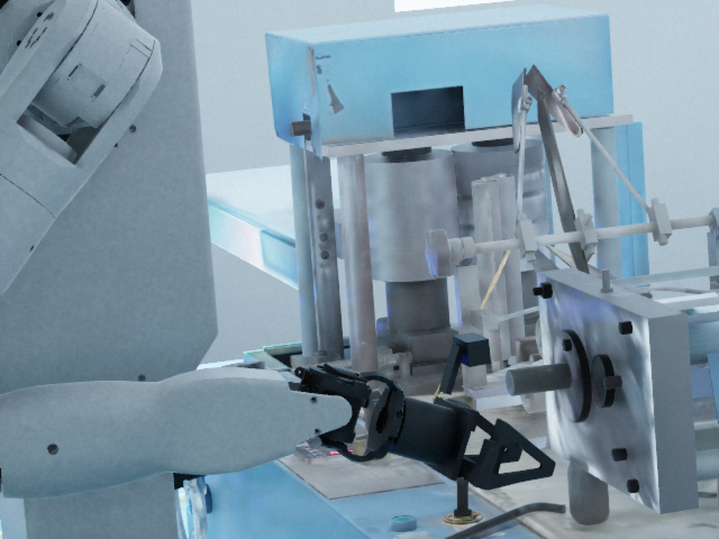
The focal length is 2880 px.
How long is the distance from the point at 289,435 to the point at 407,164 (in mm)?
1254

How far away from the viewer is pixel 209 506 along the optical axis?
3.933 meters

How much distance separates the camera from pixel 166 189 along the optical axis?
2.911 m

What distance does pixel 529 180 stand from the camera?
12.997ft

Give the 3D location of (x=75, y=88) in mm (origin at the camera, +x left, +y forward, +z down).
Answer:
(265, 2690, -169)

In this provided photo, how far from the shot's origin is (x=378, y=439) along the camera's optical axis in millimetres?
2758

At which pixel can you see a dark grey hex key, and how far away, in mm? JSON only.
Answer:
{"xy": [553, 508], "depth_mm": 3208}

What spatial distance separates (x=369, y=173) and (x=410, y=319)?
0.210m

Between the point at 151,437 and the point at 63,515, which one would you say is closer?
the point at 151,437

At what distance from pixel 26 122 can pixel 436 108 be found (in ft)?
4.242

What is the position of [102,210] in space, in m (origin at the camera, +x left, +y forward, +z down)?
(0.258, 2.895, -0.059)

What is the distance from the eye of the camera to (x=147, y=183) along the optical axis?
2904 millimetres

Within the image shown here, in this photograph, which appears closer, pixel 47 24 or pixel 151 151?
pixel 47 24

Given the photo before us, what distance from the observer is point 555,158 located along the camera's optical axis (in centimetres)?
361.1

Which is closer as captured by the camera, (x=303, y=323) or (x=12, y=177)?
(x=12, y=177)

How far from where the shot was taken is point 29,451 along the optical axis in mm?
2656

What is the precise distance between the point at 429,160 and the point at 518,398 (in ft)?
1.628

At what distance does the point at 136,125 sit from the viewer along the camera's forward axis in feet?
9.490
